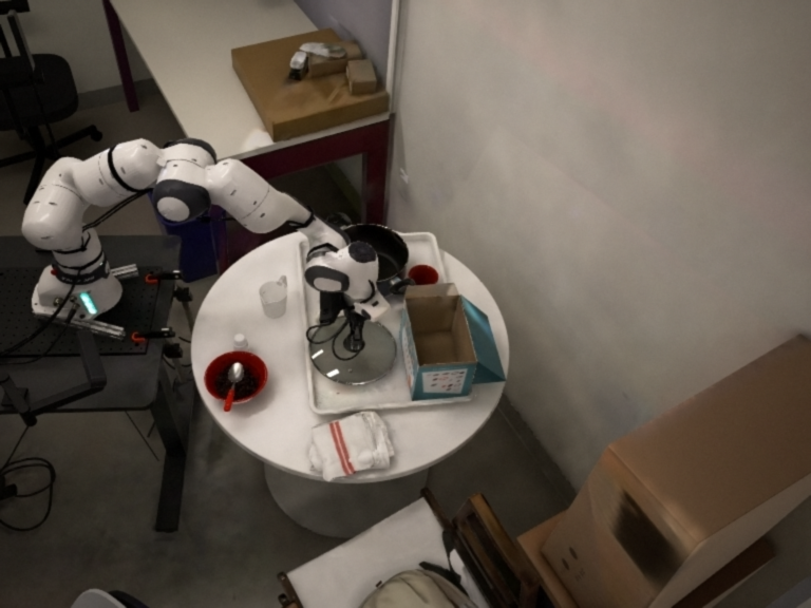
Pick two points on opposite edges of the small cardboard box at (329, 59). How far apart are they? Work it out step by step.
Physical span ≈ 21.0 cm
Opposite edges: (309, 63), (361, 53)
Apparent span = √((361 − 309)² + (63 − 53)²) = 53 px
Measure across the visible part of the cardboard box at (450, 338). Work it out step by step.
Physical span ≈ 26.0 cm
Opposite edges: (401, 347), (491, 331)
Apparent span = √((491 − 401)² + (347 − 331)²) = 91 px
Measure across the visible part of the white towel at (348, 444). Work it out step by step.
Physical span ≈ 18.4 cm
Opposite edges: (319, 454), (387, 432)
Apparent span = √((387 − 319)² + (454 − 432)²) = 71 px
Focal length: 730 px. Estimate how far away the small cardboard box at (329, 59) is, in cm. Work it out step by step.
Depth = focal length × physical span / apparent span = 730 × 21.0 / 53 = 289.2 cm
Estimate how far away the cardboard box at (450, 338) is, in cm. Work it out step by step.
Depth = focal length × physical span / apparent span = 730 × 26.0 / 91 = 208.6 cm
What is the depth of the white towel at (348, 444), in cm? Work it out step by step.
Depth = focal length × physical span / apparent span = 730 × 18.4 / 71 = 189.2 cm
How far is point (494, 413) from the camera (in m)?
2.873
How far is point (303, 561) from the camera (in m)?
2.436
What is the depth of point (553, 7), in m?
1.861
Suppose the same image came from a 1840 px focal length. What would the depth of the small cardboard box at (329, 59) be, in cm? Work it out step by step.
Depth = focal length × physical span / apparent span = 1840 × 21.0 / 53 = 729.1 cm
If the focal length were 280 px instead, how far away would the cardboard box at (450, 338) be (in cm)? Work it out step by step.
Depth = focal length × physical span / apparent span = 280 × 26.0 / 91 = 80.0 cm
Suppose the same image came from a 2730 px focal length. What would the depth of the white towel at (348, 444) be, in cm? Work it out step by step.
Depth = focal length × physical span / apparent span = 2730 × 18.4 / 71 = 707.5 cm
